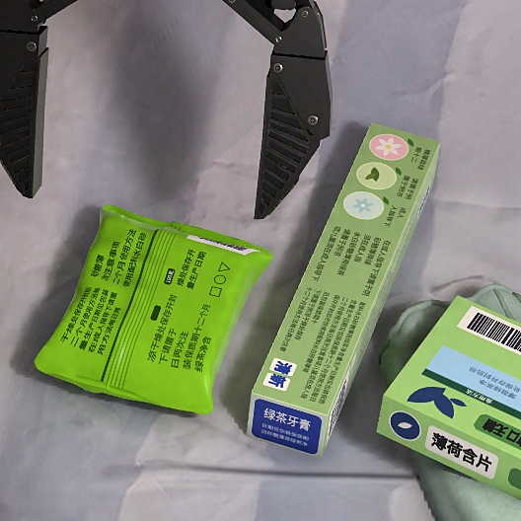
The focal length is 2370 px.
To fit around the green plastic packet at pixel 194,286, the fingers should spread 76 mm.
